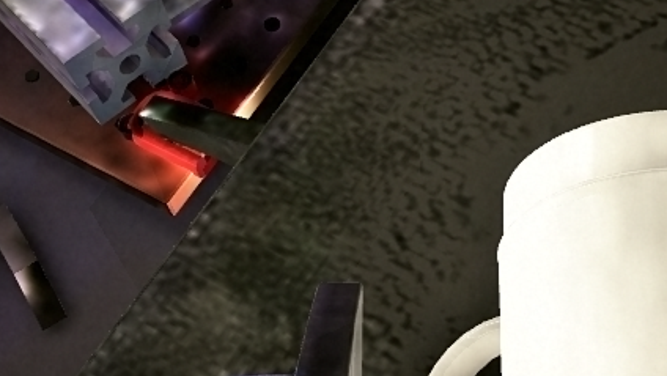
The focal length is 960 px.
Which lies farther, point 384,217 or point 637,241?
point 384,217

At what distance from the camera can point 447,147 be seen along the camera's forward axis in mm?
261

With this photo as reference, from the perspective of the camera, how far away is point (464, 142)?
0.261 meters

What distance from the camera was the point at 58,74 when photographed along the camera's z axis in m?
0.405

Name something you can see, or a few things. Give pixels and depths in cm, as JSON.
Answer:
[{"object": "curved strip", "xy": [33, 274], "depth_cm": 39.3}]

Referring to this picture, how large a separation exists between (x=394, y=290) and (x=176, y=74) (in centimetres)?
19.6

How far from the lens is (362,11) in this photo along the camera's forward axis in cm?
28.7

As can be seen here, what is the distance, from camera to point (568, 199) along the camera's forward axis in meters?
0.182

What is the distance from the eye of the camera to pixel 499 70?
271 millimetres

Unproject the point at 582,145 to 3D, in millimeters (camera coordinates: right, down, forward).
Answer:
(49, -9, 186)

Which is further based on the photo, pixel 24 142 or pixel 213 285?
pixel 24 142

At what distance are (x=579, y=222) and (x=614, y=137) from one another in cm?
1.9

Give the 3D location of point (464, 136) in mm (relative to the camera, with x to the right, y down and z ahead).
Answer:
(36, -14, 262)

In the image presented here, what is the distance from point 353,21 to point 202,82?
0.142 metres

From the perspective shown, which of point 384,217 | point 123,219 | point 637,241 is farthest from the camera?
point 123,219

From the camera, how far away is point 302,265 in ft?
0.817

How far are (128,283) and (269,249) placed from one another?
153mm

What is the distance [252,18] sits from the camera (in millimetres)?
428
